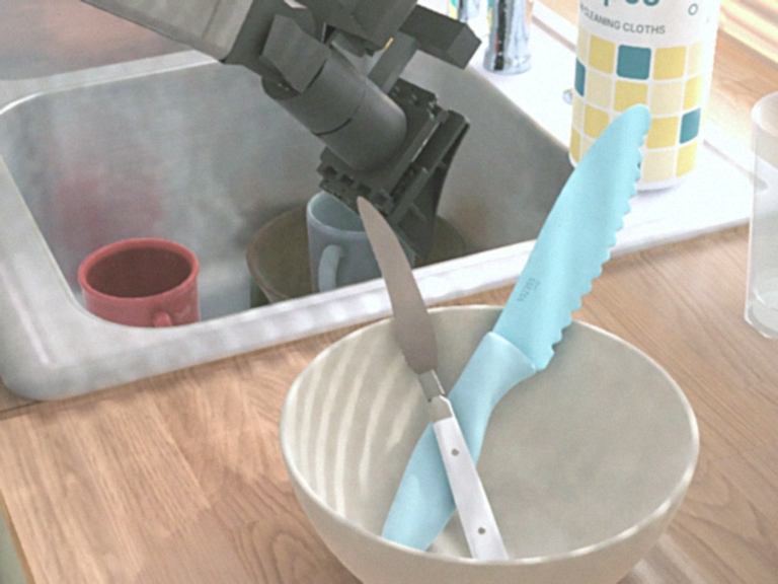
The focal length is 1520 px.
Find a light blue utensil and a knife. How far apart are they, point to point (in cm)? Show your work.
Light blue utensil: at (591, 201), depth ≈ 80.1 cm
Knife: at (419, 324), depth ≈ 77.4 cm
Gap across the image ≈ 11.2 cm
Depth gap = 80.1 − 77.4 = 2.7 cm
Distance = √(gap across the image² + depth gap²) = √(11.2² + 2.7²) = 11.5 cm
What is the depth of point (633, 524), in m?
0.727
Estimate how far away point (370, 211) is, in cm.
80.5
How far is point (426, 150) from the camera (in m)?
1.130
